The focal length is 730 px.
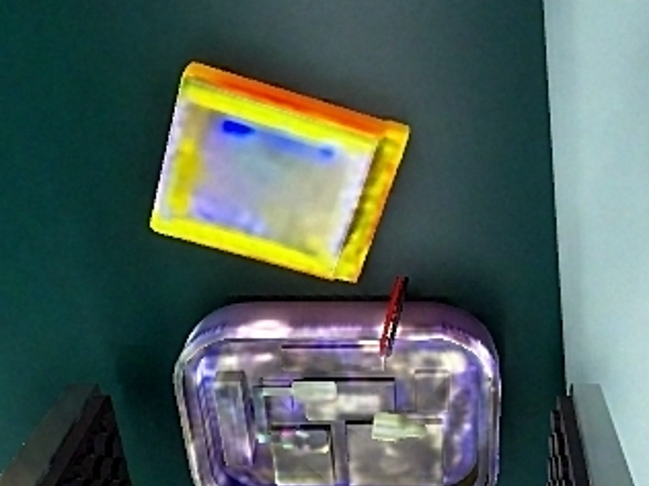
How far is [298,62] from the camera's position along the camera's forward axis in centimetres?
10.0

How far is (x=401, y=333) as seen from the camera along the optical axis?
4.33 inches

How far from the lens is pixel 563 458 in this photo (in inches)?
4.03

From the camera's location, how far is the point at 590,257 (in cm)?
11.0

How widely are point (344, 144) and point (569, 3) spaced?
1.41 inches

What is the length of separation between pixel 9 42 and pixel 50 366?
0.057 metres

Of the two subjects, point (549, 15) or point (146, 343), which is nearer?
point (549, 15)

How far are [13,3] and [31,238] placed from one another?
3.8 cm

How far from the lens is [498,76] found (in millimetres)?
96

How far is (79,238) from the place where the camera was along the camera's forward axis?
0.122 meters

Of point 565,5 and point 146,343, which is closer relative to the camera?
point 565,5

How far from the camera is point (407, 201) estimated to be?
0.110 metres

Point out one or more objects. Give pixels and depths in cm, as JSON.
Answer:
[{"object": "clear rounded rectangular module", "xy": [426, 472], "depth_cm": 12.9}]

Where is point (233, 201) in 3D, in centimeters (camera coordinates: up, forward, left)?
(0.6, 10.7, 1.2)

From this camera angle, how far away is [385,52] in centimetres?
9.7

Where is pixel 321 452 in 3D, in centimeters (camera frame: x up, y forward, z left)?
(-3.3, 12.9, -0.1)

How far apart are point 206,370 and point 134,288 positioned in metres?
0.017
